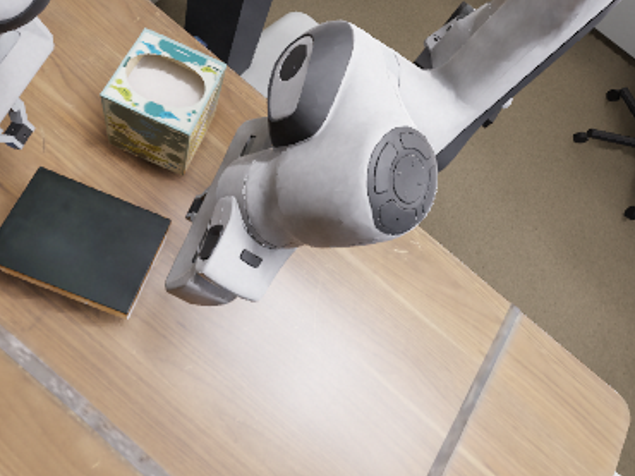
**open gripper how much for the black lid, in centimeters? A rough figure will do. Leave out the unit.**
11

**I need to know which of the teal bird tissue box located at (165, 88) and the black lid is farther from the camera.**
teal bird tissue box

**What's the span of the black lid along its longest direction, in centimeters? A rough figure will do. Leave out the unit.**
16

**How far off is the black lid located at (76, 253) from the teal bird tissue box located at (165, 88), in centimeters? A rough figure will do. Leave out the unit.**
22

